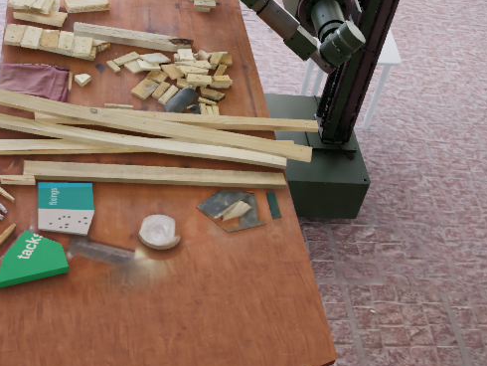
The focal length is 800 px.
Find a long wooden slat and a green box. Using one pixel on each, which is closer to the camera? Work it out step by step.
Long wooden slat: pixel (138, 126), depth ≈ 211.3 cm
Green box: pixel (41, 250), depth ≈ 179.6 cm
Compare the depths: 179.6 < 211.3
Answer: green box
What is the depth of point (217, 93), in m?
2.299
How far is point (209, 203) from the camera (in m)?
2.006
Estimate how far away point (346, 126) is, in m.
3.029
